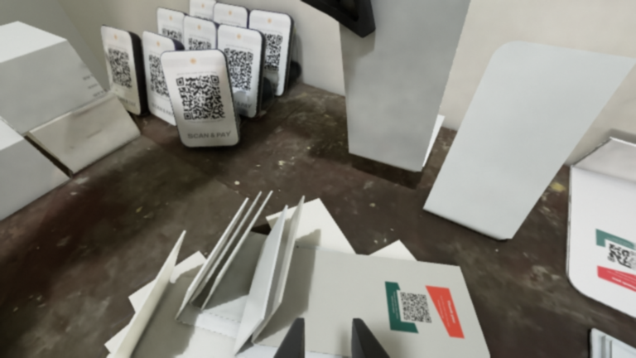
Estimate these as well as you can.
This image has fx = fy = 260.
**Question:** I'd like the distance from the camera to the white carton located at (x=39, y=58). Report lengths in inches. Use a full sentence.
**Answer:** From the lens, the white carton located at (x=39, y=58) is about 13.7 inches away.

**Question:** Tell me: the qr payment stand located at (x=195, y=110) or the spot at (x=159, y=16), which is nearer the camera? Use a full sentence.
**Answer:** Between the qr payment stand located at (x=195, y=110) and the spot at (x=159, y=16), the lens is nearest to the qr payment stand located at (x=195, y=110).

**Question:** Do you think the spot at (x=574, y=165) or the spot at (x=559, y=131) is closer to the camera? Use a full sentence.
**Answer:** Between the spot at (x=574, y=165) and the spot at (x=559, y=131), the one that comes first in depth is the spot at (x=559, y=131).

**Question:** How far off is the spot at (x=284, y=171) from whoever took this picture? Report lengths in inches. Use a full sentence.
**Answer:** Seen from the camera, the spot at (x=284, y=171) lies at a depth of 16.2 inches.

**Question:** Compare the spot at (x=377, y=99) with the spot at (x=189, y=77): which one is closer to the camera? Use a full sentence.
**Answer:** Of the spot at (x=377, y=99) and the spot at (x=189, y=77), the lower depth value goes to the spot at (x=377, y=99).

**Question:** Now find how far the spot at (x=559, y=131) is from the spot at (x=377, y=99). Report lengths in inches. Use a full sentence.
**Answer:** The actual distance between the spot at (x=377, y=99) and the spot at (x=559, y=131) is close to 6.9 inches.

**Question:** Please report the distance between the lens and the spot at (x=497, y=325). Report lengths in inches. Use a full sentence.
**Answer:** The distance between the lens and the spot at (x=497, y=325) is 10.2 inches.

